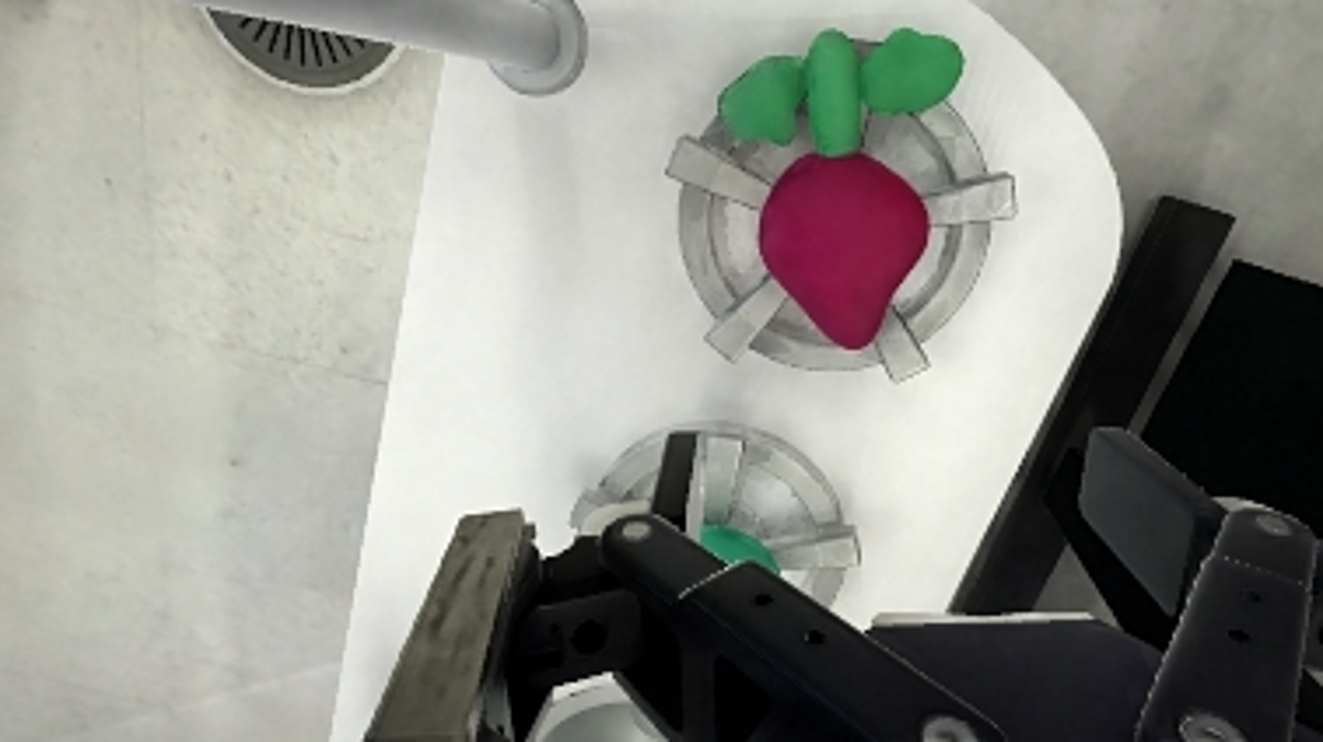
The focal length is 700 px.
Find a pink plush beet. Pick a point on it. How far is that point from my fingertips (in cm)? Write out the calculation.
Where the fingertips would meet: pixel (880, 441), depth ~ 16.9 cm
Pink plush beet: pixel (824, 260), depth ~ 24.3 cm
Forward = object depth - fingertip depth = 24.3 - 16.9 = 7.4 cm
Right of the fingertips ~ -0.5 cm
Down from the fingertips ~ -5.2 cm
Distance = sqrt(forward**2 + right**2 + down**2) = sqrt(7.4**2 + (-0.5)**2 + (-5.2)**2) = 9.1 cm
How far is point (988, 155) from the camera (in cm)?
29.0
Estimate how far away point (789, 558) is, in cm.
32.6
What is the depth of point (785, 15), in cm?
27.8
